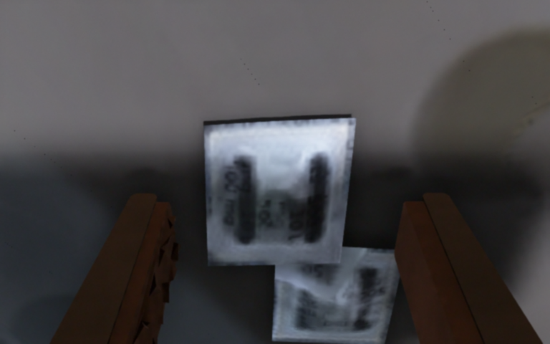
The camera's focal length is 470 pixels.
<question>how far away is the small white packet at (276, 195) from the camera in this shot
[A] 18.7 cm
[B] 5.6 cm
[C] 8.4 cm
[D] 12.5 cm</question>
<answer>[C]</answer>
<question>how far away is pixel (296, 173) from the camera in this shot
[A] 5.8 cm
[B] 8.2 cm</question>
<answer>[B]</answer>
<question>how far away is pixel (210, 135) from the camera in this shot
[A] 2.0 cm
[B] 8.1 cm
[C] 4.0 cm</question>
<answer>[B]</answer>
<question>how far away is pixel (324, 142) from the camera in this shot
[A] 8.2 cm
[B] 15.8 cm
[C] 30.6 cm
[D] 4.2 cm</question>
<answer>[A]</answer>
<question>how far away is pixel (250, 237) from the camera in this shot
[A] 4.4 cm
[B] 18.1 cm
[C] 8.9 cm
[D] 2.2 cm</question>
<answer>[C]</answer>
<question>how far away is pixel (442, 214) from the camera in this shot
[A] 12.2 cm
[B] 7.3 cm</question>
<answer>[B]</answer>
